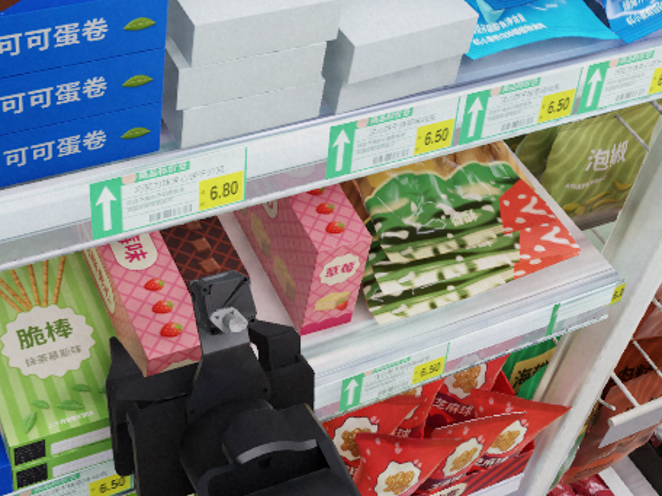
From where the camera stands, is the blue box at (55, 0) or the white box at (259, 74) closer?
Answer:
That would be the blue box.
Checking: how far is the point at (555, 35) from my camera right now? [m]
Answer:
About 0.598 meters.
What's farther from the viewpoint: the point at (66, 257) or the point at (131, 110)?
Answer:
The point at (66, 257) lies farther out.
